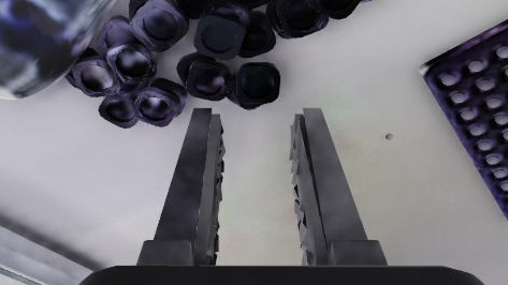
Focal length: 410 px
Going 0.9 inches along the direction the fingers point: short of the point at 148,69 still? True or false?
False.
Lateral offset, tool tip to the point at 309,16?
Right: 0.5 inches.
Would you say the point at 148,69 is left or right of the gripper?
Left.
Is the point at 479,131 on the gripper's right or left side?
Right.
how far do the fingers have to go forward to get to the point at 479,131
0.6 inches.
